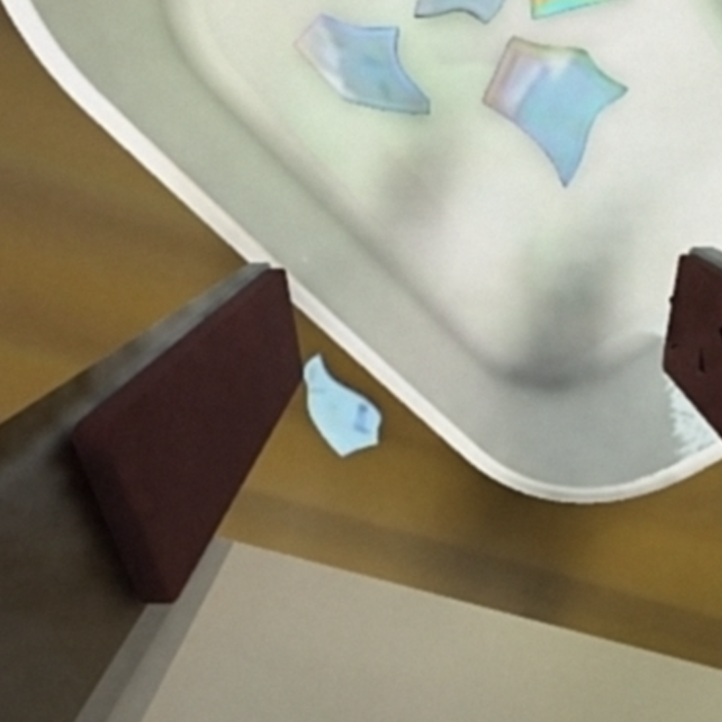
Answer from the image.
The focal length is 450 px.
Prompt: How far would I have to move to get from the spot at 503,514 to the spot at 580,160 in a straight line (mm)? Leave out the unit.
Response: 184

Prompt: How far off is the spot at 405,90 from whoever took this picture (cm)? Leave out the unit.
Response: 14.5

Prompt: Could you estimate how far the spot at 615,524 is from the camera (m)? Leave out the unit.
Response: 0.236

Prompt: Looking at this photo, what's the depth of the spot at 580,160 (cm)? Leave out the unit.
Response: 14.4

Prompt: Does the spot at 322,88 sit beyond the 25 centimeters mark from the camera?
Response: nope

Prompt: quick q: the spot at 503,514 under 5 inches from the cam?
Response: nope

